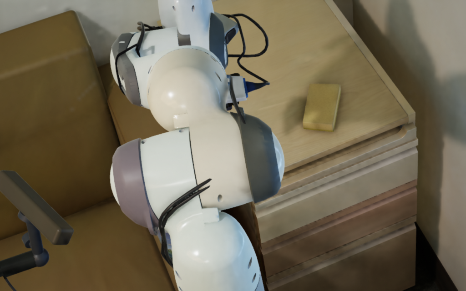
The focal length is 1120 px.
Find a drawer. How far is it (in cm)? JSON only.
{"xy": [398, 198], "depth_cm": 255.1}
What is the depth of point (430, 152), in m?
2.66
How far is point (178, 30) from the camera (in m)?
1.74
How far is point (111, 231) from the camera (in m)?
2.63
